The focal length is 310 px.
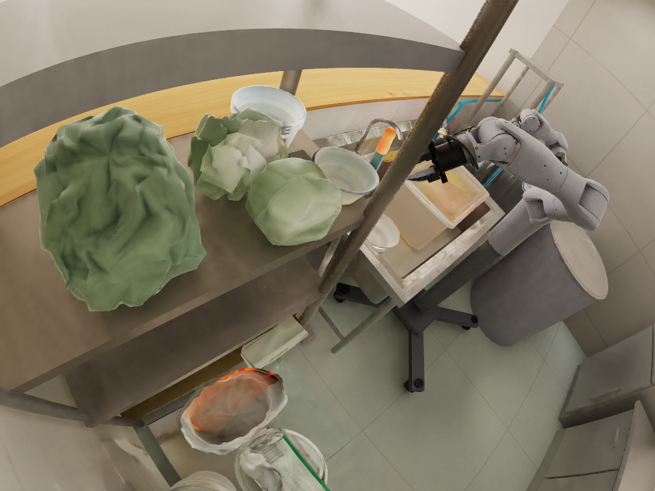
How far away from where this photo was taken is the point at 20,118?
12.4 centimetres

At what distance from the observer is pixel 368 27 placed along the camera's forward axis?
29.6cm

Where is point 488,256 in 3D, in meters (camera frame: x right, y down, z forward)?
(0.725, 0.048, 1.272)

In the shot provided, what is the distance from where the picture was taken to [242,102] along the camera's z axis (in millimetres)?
798

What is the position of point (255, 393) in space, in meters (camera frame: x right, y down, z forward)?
(-0.278, 0.573, 1.088)

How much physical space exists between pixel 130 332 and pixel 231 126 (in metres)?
0.45

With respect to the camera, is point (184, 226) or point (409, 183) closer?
point (184, 226)

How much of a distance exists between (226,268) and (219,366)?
87.9cm

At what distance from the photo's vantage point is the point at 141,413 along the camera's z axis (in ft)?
3.35

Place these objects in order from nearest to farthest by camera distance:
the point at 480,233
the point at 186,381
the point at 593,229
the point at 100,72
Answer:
the point at 100,72 < the point at 593,229 < the point at 186,381 < the point at 480,233

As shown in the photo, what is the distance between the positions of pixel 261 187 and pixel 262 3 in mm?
341

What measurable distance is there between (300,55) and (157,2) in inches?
6.40

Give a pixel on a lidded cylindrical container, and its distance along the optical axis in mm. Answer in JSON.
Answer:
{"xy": [579, 243], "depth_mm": 1508}

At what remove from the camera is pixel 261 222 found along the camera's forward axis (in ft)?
1.84

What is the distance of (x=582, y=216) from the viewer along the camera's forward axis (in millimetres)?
578

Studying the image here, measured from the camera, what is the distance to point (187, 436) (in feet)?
2.35

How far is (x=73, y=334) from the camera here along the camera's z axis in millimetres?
415

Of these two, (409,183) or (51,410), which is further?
(409,183)
